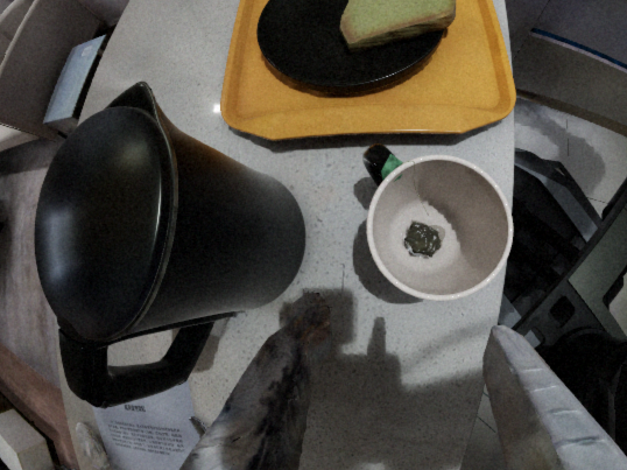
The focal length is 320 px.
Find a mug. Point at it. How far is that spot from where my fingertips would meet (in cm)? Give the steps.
Where the fingertips would meet: at (390, 341), depth: about 8.6 cm
Mug: at (450, 233), depth: about 26.8 cm
Forward = object depth - fingertip depth = 26.8 - 8.6 = 18.2 cm
Right of the fingertips: about 7.2 cm
Down from the fingertips: about -4.9 cm
Straight-line distance = sqrt(forward^2 + right^2 + down^2) = sqrt(18.2^2 + 7.2^2 + (-4.9)^2) = 20.2 cm
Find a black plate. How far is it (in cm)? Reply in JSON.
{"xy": [310, 32], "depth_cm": 27.5}
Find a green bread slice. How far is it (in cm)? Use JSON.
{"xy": [425, 9], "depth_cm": 23.3}
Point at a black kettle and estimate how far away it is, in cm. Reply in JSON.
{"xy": [202, 218], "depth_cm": 13.2}
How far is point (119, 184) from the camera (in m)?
0.10
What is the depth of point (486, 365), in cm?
7.9
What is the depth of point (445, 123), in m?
0.25
